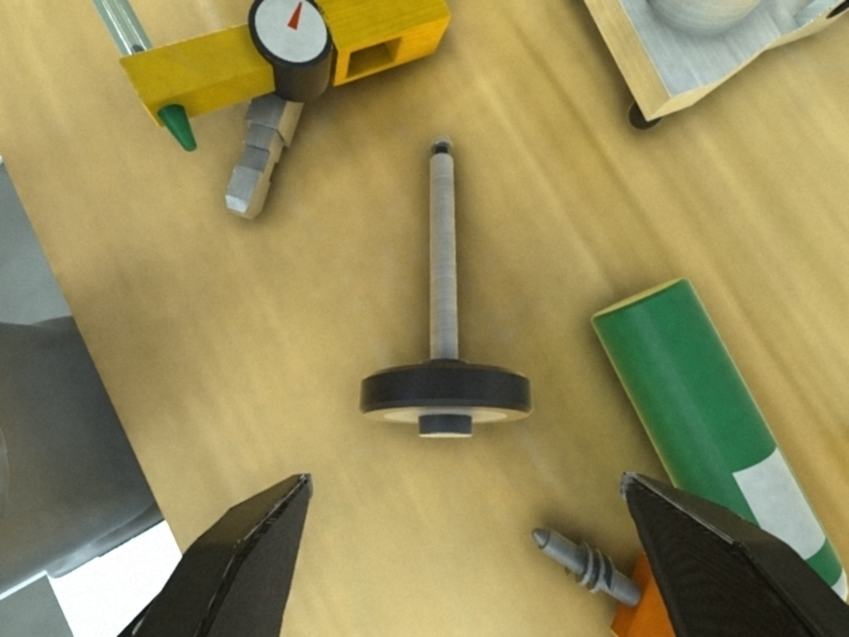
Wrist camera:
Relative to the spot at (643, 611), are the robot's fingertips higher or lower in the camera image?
The robot's fingertips are higher in the camera image.
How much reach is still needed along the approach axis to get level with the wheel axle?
The wheel axle: 0.010m.
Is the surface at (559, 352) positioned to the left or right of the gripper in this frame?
Going by the photo, right.
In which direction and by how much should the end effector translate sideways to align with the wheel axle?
Looks like 0.007m right.
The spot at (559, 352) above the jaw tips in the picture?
Yes.
